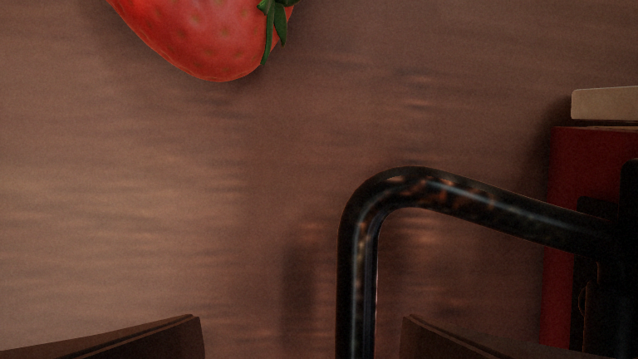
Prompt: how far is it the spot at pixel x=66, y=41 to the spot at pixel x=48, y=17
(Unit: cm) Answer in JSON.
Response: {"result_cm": 0.7}

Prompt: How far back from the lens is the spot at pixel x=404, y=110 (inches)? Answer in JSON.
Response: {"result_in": 5.9}

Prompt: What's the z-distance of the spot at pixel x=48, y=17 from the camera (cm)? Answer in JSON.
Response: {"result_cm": 13.6}

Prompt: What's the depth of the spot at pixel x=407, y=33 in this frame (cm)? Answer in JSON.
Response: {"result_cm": 14.9}

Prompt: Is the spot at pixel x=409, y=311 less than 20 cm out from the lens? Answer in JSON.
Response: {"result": true}

